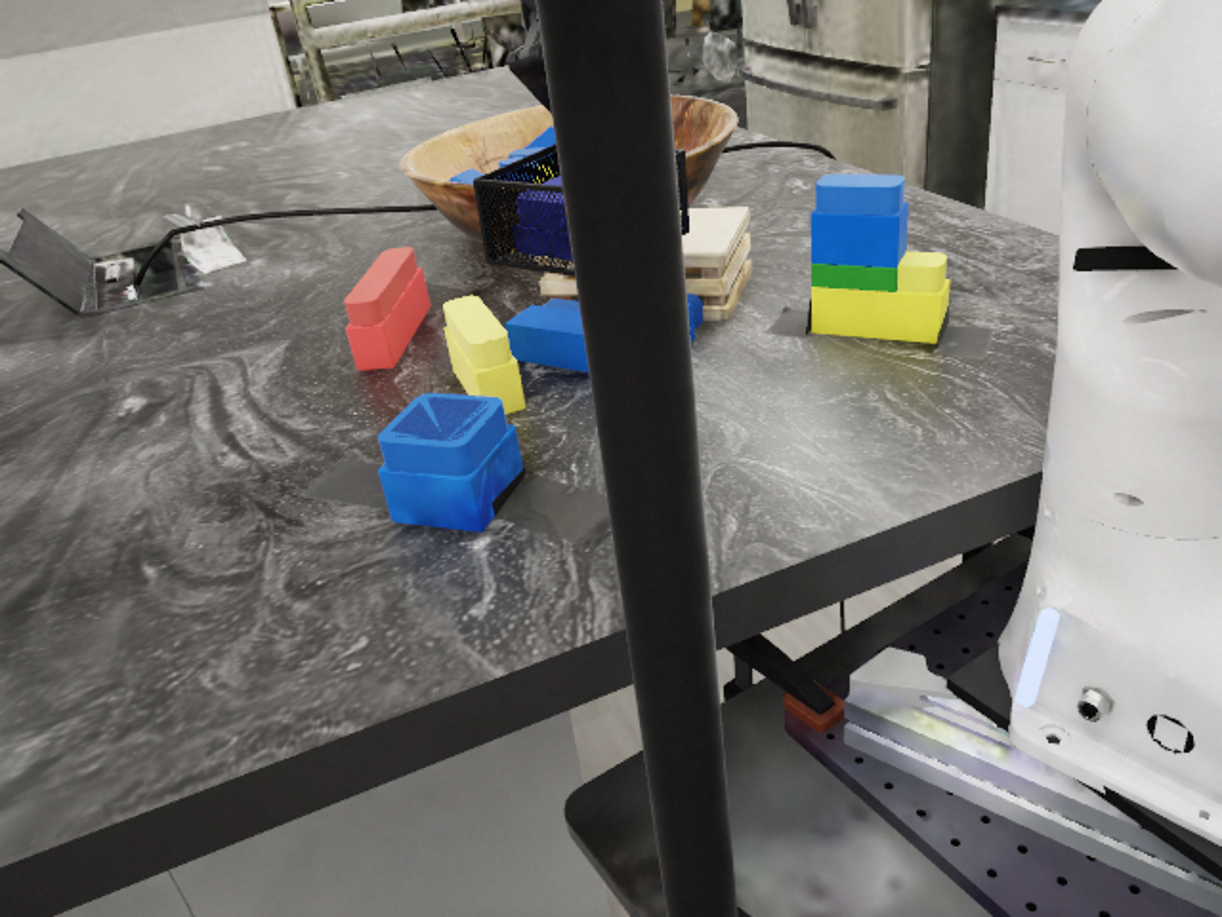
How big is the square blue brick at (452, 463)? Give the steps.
True span ≈ 8.8 cm
Opposite edges: (384, 463), (522, 463)
Apparent span = 522 - 384 = 138 px
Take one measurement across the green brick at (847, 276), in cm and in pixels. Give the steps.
True span ≈ 6.2 cm
Opposite edges: (811, 274), (897, 280)
Apparent span = sqrt((897 - 811)^2 + (280 - 274)^2) = 86 px
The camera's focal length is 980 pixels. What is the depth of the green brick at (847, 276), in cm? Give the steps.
Depth = focal length * true span / apparent span = 980 * 6.2 / 86 = 70.7 cm
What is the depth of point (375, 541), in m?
0.593
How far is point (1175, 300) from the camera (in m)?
0.464
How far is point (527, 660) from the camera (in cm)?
48.8
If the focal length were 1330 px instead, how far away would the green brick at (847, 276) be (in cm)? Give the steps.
Depth = focal length * true span / apparent span = 1330 * 6.2 / 86 = 95.9 cm
